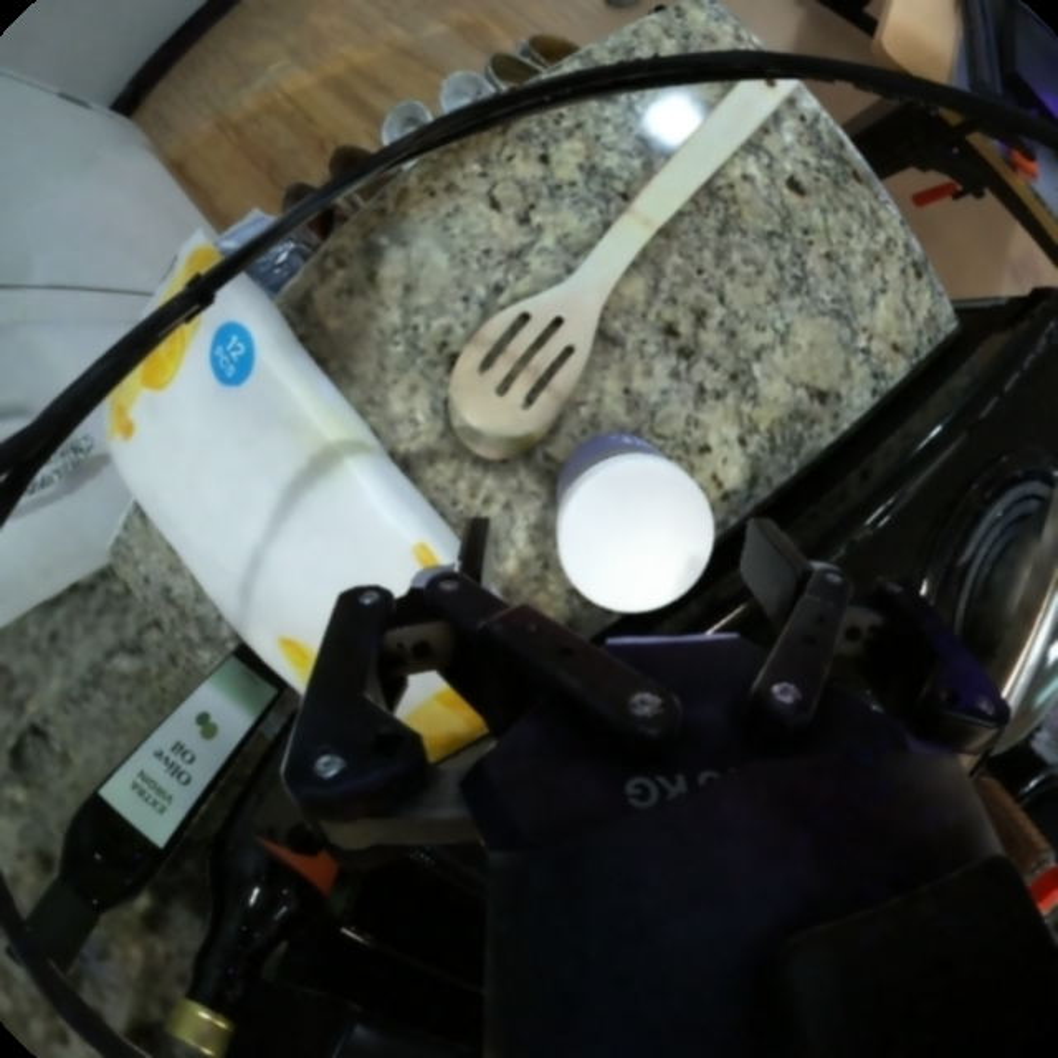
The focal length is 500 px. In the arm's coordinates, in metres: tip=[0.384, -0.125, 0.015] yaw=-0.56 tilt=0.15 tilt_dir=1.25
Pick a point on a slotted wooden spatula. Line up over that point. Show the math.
Slotted wooden spatula: at (738, 114)
Spot straight below the gripper: (610, 512)
Offset right in the picture ≈ 0.083 m
Offset up in the picture ≈ 0.215 m
Picture right, in the arm's axes = (cos(yaw), sin(yaw)) = (cos(-0.56), sin(-0.56)) = (0.847, -0.531)
Picture up, in the arm's axes = (-sin(yaw), cos(yaw)) = (0.531, 0.847)
Move = offset right · picture right + offset up · picture up = 0.083 · (0.847, -0.531) + 0.215 · (0.531, 0.847) = (0.184, 0.138) m
Target = tip + move = (0.384, -0.125) + (0.184, 0.138) = (0.568, 0.013) m
Length of the move = √(0.184² + 0.138²) = 0.230 m
Lined up to begin with (within 0.02 m)? 0.230 ≥ 0.02, so no
